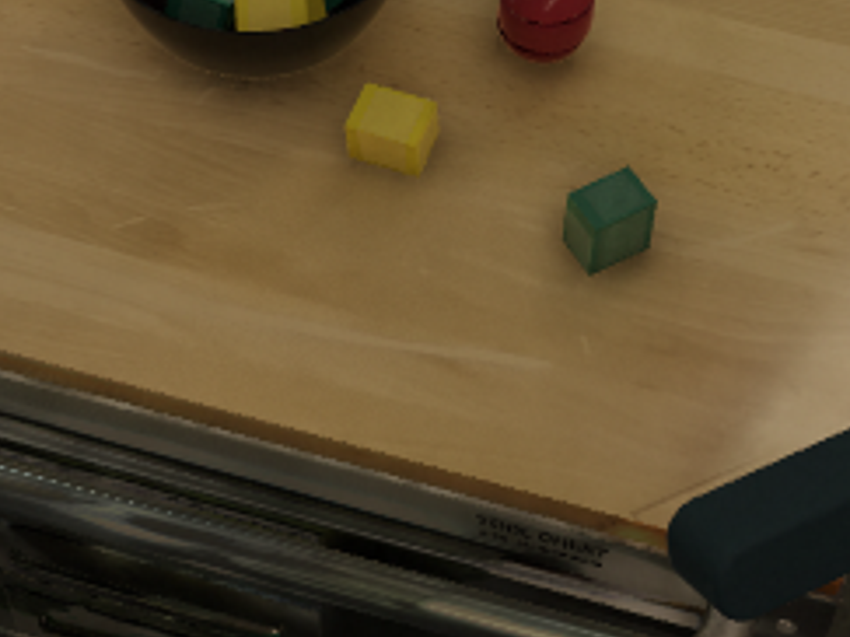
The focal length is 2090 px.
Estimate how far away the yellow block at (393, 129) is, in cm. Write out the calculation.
Physical span ≈ 4.5 cm
Opposite edges: (349, 117), (433, 141)
Span in pixels = √((433 − 349)² + (141 − 117)²) = 87 px
Depth = focal length × physical span / span in pixels = 2090 × 4.5 / 87 = 108.1 cm
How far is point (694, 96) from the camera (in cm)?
113.2
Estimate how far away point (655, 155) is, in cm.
110.7
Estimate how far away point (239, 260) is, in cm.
105.8
